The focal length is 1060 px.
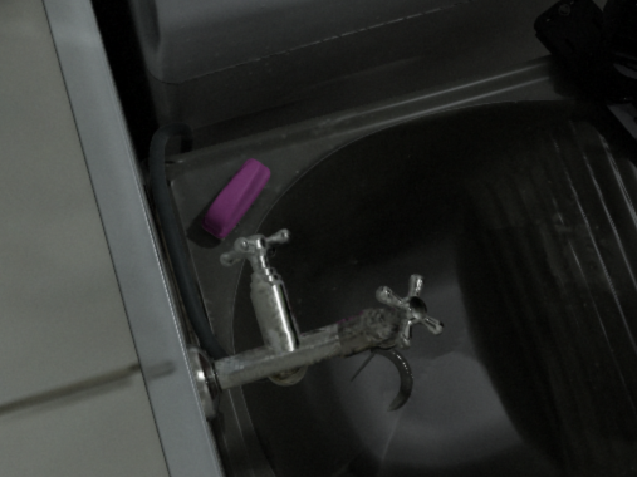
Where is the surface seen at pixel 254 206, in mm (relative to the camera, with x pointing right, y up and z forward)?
(-64, 32, 1059)

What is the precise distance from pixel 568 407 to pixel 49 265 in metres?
0.752

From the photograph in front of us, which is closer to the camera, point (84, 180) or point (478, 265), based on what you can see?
point (84, 180)

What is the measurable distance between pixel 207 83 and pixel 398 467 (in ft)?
1.533

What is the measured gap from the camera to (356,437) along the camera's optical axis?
1170mm

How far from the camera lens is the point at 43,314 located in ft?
1.690

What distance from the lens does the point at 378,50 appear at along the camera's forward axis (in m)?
1.225

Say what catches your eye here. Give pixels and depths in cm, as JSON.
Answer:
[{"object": "hose", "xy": [160, 134], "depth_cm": 106.1}, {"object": "tap handle", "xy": [255, 242], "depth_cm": 79.1}, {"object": "chrome tap", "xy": [274, 308], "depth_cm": 77.5}]

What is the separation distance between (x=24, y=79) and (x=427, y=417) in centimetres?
75.5

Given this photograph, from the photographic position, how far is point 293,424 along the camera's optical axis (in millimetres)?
1130

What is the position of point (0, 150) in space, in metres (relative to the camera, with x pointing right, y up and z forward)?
(-0.159, 0.044, 0.533)

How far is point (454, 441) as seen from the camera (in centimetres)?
118.2

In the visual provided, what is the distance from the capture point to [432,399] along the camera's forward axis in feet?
3.923

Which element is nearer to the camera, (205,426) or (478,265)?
(205,426)

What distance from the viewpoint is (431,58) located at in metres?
1.308

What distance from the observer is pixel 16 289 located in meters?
0.517

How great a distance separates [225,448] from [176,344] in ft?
1.602
